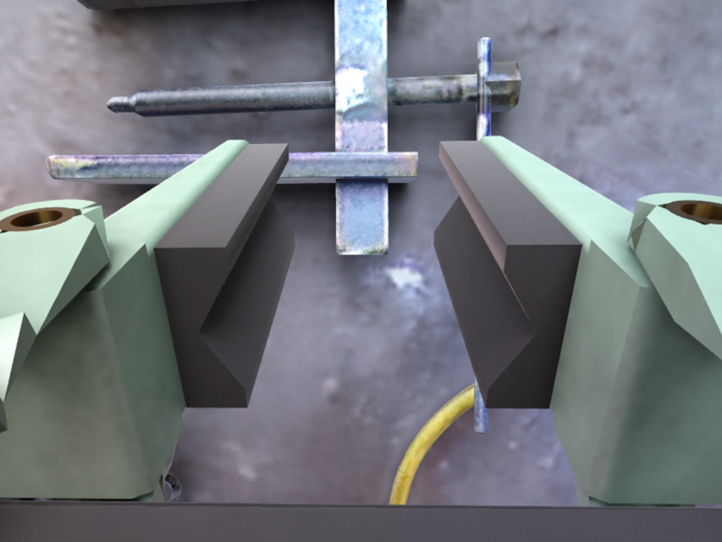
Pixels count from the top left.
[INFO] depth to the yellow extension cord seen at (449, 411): 6.8 in
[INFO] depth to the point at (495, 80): 5.8 in
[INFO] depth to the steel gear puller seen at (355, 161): 5.6 in
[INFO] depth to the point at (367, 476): 7.1 in
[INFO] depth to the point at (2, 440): 1.9 in
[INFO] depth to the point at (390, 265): 6.8 in
